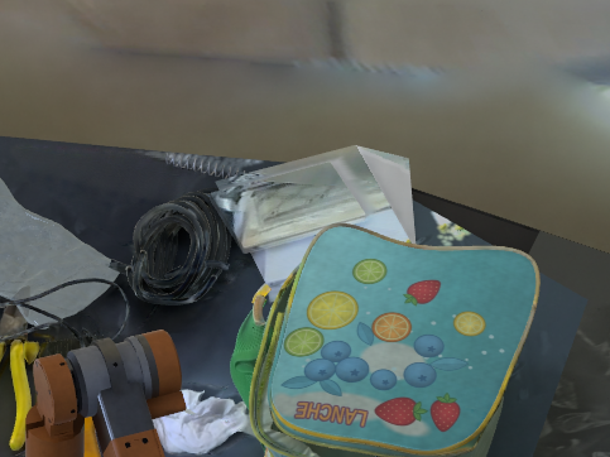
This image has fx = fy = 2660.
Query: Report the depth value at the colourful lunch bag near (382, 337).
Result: around 2.22 m
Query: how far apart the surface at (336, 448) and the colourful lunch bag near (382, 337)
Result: around 0.11 m
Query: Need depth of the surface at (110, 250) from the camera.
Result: around 2.48 m
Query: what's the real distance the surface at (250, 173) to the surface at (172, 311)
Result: around 0.18 m
